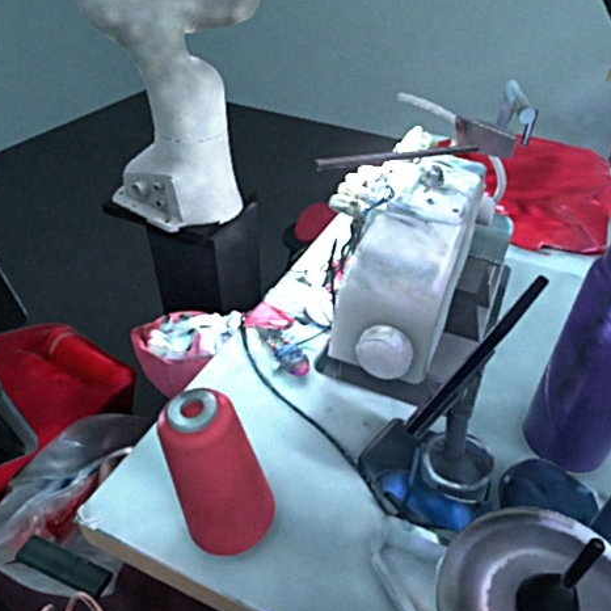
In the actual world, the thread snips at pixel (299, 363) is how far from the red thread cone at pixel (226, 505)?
9.2in
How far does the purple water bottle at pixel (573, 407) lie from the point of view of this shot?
18.9in
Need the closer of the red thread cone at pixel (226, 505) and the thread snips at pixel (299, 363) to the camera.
the red thread cone
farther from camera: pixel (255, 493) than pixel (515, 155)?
no
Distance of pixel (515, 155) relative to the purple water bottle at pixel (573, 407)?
29.2in
